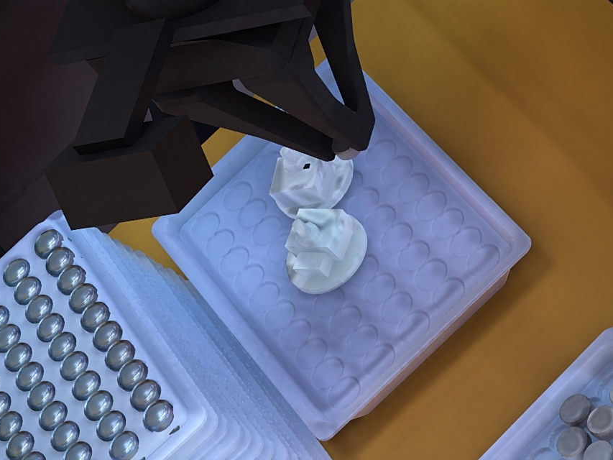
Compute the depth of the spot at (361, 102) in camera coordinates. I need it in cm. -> Around 97.9cm.
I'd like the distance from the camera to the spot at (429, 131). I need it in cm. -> Around 104.6cm.
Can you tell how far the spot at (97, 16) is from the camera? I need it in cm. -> Around 93.4cm.
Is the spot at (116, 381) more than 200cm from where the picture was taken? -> No.
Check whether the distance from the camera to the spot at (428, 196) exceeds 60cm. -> Yes.
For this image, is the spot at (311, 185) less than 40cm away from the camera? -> No.
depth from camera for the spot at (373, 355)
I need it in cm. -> Around 98.2cm.
